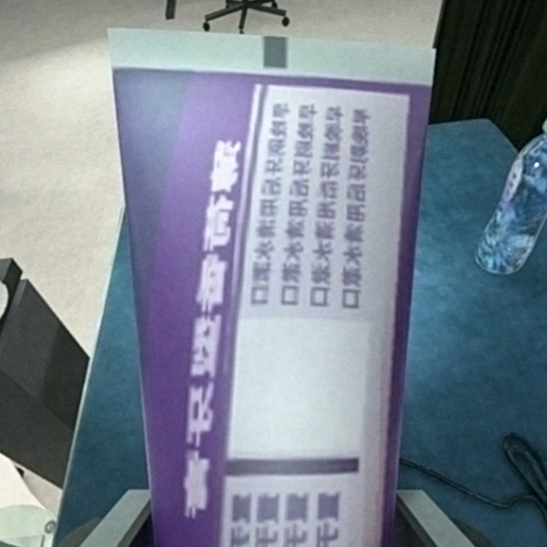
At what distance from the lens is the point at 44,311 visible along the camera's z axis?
574mm

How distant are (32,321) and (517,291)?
60.6 centimetres

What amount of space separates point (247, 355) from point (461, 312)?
45.2 cm

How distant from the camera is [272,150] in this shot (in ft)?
0.237

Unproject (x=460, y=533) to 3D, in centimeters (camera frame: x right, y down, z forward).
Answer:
(2.7, 3.8, 5.3)

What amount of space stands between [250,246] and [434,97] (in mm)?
1214

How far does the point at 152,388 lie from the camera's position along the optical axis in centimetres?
6.1

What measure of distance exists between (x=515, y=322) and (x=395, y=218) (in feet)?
1.462

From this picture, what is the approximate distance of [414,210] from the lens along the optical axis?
2.93 inches

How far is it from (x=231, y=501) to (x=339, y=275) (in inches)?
1.48

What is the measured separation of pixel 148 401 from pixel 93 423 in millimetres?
387

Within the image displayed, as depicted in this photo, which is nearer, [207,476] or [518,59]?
[207,476]

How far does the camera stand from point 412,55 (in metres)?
0.082

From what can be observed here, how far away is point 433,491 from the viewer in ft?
1.050

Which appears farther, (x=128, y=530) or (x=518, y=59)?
(x=518, y=59)

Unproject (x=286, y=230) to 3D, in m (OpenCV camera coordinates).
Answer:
(0.002, -0.006, 0.067)

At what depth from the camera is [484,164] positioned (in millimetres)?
653

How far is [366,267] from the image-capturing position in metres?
0.067

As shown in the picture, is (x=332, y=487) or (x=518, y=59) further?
(x=518, y=59)

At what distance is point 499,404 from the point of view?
0.374 m

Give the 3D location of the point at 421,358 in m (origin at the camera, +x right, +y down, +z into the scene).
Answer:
(0.154, 0.091, 0.417)
